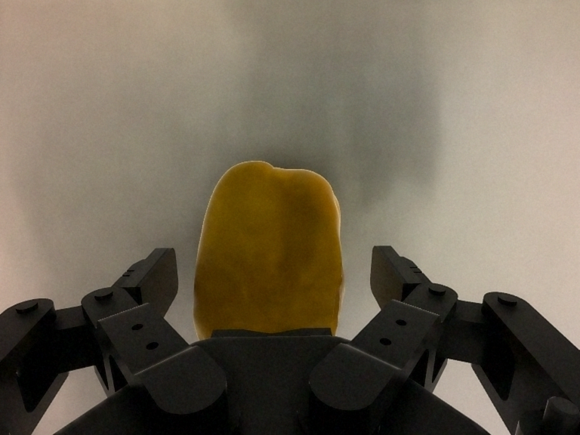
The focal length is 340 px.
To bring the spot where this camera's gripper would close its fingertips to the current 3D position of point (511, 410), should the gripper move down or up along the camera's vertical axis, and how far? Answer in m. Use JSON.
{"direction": "down", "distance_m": 0.028}

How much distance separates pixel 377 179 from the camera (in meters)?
0.186

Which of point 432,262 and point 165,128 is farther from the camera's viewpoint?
point 432,262

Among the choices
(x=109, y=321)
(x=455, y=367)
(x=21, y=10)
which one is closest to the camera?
(x=109, y=321)

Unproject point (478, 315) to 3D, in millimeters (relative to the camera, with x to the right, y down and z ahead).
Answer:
(56, 29, 101)

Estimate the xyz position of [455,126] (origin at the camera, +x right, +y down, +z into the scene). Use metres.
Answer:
(0.088, -0.048, 0.179)

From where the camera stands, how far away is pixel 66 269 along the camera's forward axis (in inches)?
7.76

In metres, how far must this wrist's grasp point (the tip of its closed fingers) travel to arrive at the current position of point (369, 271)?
0.074

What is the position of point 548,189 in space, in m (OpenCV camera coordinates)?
(0.146, -0.016, 0.191)

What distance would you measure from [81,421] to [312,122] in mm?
153

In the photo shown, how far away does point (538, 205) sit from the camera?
0.193 m

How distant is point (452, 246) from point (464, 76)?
0.306ft

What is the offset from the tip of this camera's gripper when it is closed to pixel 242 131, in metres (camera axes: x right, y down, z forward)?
(-0.018, -0.065, 0.023)

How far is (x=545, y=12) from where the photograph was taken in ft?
0.541

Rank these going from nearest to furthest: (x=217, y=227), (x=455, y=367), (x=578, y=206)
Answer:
(x=217, y=227), (x=578, y=206), (x=455, y=367)

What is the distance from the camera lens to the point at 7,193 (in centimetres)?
18.3

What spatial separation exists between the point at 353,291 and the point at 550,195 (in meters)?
0.124

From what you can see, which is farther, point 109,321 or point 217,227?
point 217,227

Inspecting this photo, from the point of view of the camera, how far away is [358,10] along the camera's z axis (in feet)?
0.533

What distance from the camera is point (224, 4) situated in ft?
0.525

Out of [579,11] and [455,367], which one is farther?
[455,367]

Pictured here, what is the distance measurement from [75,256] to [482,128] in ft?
0.779

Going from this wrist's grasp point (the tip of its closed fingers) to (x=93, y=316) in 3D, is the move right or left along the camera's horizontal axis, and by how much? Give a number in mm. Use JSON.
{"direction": "left", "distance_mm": 46}

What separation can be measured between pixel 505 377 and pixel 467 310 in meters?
0.020

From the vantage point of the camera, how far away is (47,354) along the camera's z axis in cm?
9.4

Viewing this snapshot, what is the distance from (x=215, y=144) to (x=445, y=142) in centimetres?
12.3

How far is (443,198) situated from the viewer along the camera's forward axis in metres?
0.191
